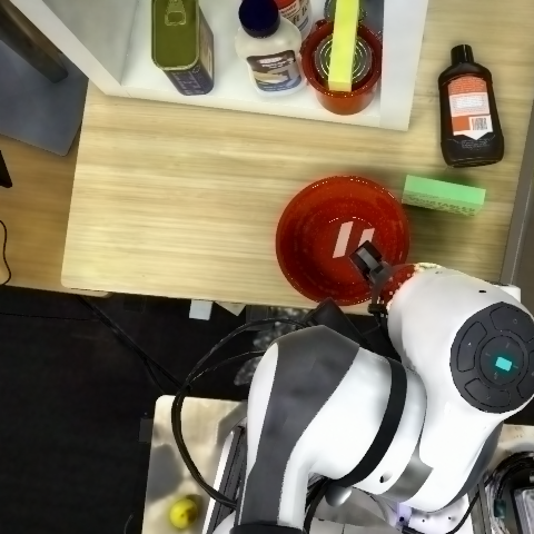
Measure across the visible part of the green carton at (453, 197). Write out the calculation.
True size ≈ 9.5 cm
Endpoints: (403, 188), (482, 203)
Size in pixels = √((482 − 403)² + (203 − 188)²) = 80 px
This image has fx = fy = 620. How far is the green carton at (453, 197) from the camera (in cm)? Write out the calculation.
Distance from the camera = focal length × true size ÷ size in pixels = 620 × 9.5 ÷ 80 = 73.6 cm
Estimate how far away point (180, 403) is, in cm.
56.7
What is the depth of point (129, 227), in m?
0.81
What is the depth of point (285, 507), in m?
0.39
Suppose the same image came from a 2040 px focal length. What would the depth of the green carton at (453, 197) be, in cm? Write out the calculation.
Distance from the camera = focal length × true size ÷ size in pixels = 2040 × 9.5 ÷ 80 = 242.2 cm
